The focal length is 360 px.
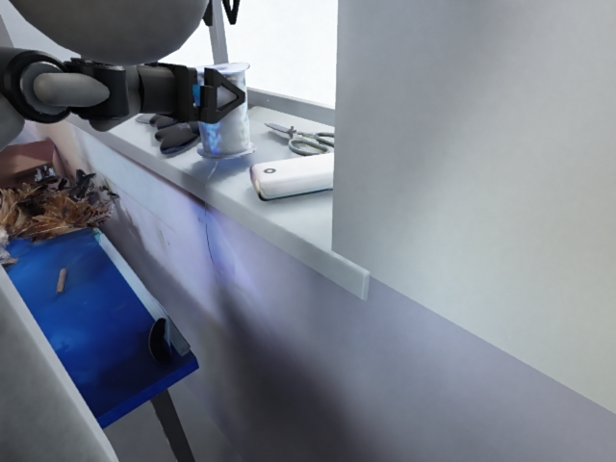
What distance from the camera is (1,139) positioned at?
31.2 cm

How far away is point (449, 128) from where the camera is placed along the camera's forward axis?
0.231m

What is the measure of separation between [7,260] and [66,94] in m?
0.568

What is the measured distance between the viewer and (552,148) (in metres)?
0.194

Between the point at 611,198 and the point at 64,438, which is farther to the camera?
the point at 611,198

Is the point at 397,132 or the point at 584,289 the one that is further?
the point at 397,132

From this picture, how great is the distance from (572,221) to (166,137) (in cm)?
61.6

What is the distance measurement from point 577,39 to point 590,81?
0.80 inches

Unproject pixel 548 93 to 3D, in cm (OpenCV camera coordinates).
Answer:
(12.5, -7.2, 18.6)

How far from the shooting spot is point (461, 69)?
21.2 cm

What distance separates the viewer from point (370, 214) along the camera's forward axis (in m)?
0.311

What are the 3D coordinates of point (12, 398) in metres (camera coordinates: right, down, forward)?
(-0.104, 0.059, 0.126)

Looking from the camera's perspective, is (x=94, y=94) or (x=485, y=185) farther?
(x=94, y=94)

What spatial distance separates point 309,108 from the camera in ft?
2.499

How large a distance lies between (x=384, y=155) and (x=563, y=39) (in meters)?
0.126

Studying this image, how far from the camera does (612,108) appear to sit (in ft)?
0.558

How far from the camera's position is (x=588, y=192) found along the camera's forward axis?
0.190 m
